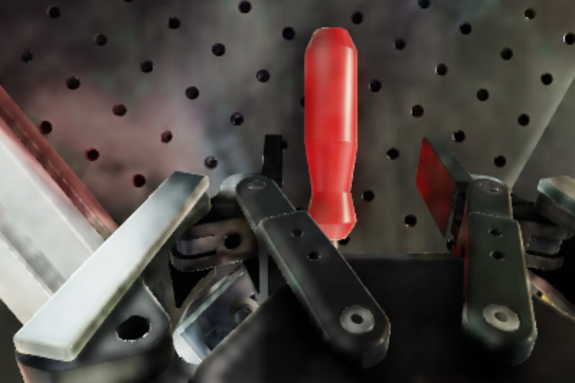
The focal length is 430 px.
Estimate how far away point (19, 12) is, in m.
0.209
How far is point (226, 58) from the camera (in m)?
0.216
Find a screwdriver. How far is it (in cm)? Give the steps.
Position in the image: (342, 113)
Edges: (305, 137), (357, 137)
Size in the image = 357 − 305 = 52 px
Real size ≈ 2.4 cm
Depth = focal length × real size / size in the image = 430 × 2.4 / 52 = 19.8 cm
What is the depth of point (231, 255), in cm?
12.2
